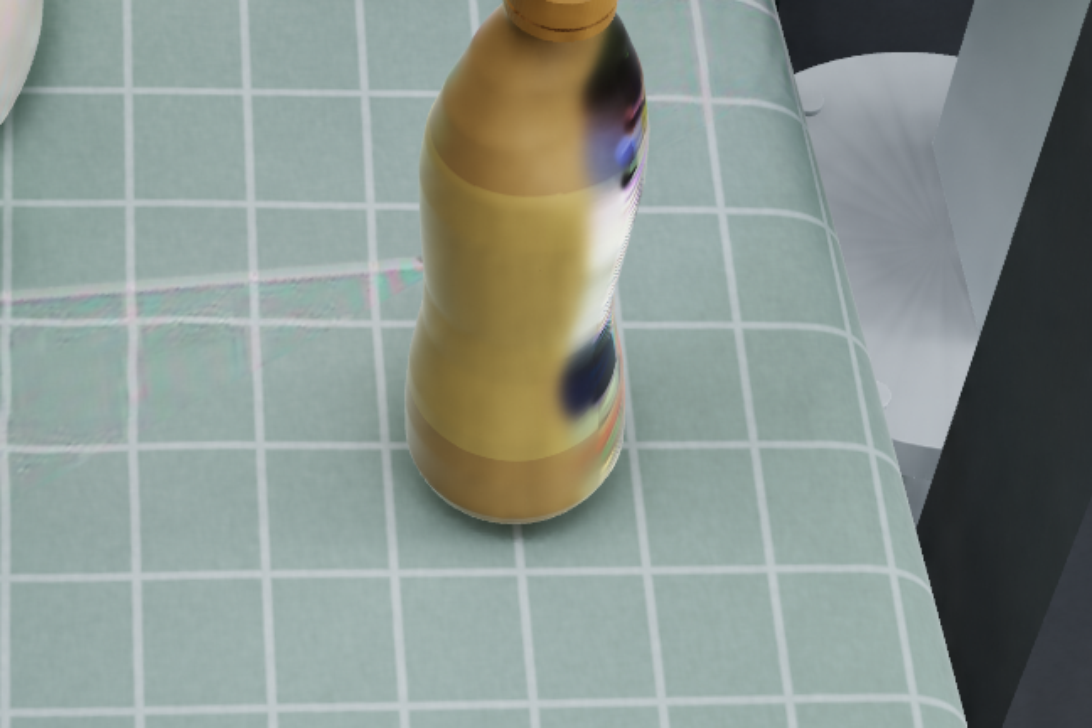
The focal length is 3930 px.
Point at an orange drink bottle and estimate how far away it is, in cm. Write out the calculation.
Location: (489, 240)
Edges: (423, 256), (619, 273)
Apparent span = √((619 - 423)² + (273 - 256)²) = 197 px
Actual span ≈ 5.7 cm
Depth = focal length × actual span / apparent span = 3930 × 5.7 / 197 = 113.7 cm
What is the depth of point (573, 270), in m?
1.111
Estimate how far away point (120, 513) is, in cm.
119.2
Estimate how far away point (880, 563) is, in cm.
122.0
